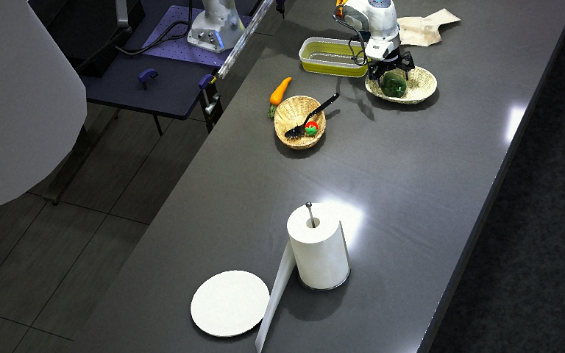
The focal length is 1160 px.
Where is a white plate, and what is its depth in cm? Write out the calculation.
Position in the image: (238, 312)
Edges: (192, 316), (268, 290)
Apparent size = sqrt((268 - 192)**2 + (316 - 290)**2) = 80 px
Real size ~ 22.9 cm
Depth = focal length * real size / apparent size = 1160 * 22.9 / 80 = 332.1 cm
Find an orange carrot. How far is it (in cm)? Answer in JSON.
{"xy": [274, 96], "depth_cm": 382.4}
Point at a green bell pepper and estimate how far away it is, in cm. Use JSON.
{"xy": [391, 89], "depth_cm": 373.4}
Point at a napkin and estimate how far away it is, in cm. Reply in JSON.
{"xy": [424, 37], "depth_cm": 394.1}
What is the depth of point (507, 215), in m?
4.539
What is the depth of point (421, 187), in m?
3.495
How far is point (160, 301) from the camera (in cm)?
337.5
